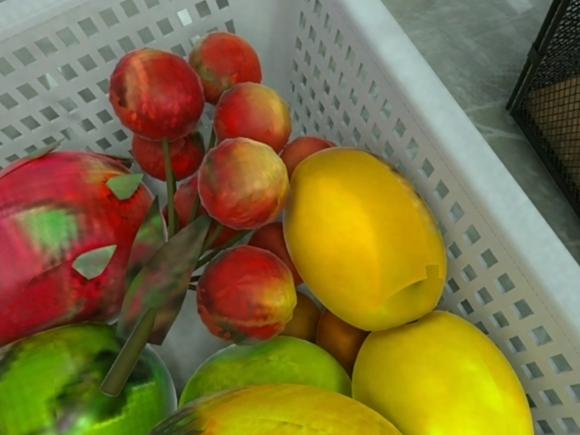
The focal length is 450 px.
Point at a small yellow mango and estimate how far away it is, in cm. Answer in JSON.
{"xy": [386, 265], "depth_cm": 16.4}
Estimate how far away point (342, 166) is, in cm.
18.2
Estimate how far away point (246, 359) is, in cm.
18.1
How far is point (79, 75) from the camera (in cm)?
22.7
